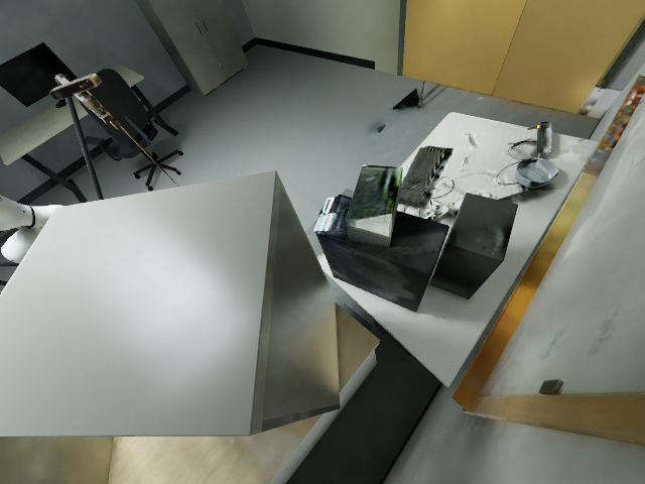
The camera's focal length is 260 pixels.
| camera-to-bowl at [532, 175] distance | 130.6 centimetres |
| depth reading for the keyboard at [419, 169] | 145.6 centimetres |
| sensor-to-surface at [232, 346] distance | 31.3 centimetres |
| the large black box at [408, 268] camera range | 78.0 centimetres |
